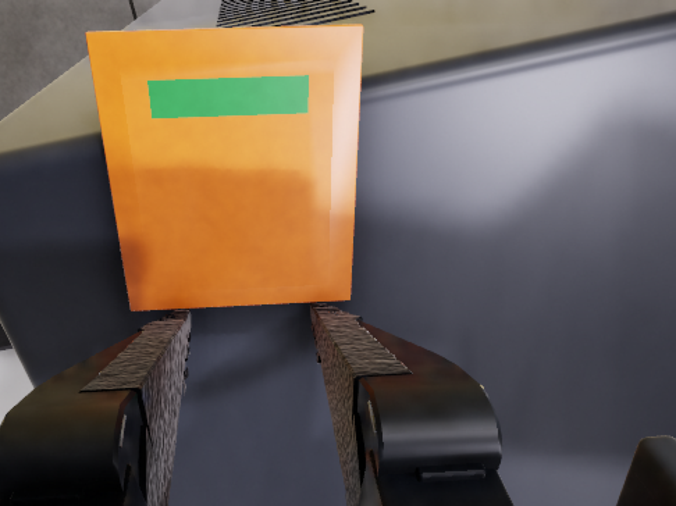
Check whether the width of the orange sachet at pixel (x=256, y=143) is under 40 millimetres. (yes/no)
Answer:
no
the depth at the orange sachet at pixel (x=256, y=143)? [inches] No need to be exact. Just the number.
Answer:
6
